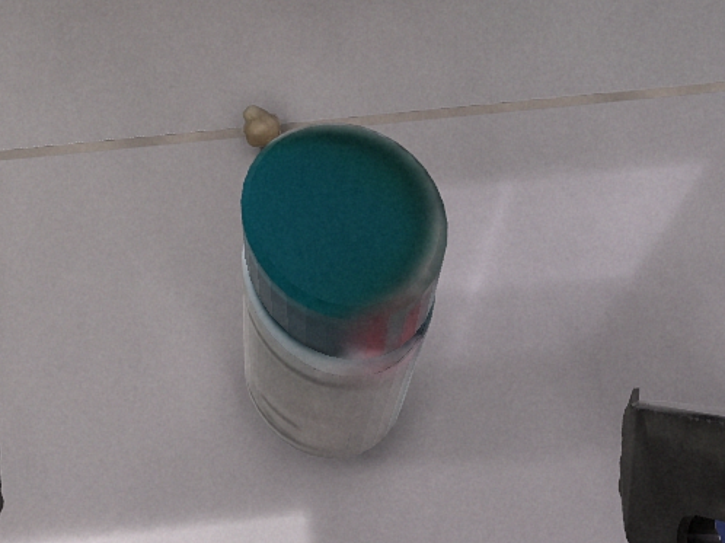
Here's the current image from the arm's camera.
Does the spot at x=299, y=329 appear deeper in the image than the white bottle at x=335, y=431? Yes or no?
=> No.
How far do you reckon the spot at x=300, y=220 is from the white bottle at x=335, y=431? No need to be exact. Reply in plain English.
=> Just about 0.06 m.
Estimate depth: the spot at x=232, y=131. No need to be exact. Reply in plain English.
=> Roughly 0.26 m.
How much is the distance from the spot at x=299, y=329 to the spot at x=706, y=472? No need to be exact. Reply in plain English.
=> 0.08 m
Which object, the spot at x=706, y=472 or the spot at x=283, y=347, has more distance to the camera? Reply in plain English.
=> The spot at x=283, y=347 is farther.
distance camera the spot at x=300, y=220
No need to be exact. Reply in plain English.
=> It's 0.15 m away.
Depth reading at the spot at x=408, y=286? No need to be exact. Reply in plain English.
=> It's roughly 0.15 m from the lens.
